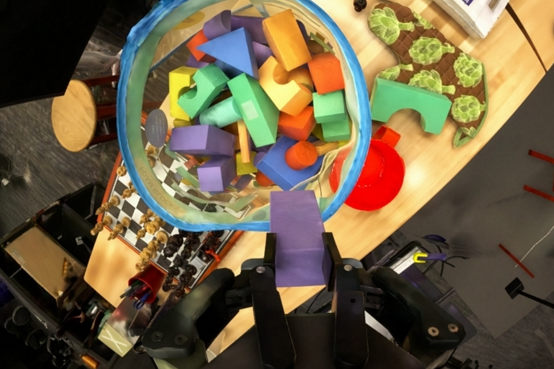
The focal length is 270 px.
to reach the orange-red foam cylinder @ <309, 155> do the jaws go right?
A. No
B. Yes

B

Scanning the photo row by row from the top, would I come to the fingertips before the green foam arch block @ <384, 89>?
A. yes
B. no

B

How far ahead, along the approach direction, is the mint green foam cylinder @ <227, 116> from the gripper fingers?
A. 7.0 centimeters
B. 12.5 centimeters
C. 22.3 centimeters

C

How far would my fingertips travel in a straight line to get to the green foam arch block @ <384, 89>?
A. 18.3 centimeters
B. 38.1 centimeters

B

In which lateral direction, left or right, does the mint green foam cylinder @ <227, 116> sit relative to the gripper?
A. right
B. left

B

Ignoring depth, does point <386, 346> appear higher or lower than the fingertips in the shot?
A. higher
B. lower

B

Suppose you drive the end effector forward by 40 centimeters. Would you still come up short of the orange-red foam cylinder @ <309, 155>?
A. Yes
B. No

B

